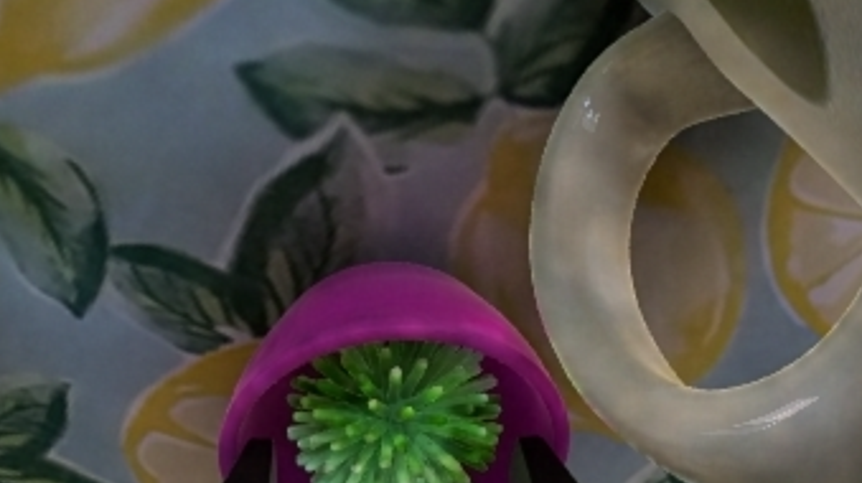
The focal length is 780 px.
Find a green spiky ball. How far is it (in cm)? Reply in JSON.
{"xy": [413, 435], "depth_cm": 12.7}
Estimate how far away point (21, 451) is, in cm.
17.4
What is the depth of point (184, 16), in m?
0.116
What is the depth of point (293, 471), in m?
0.147
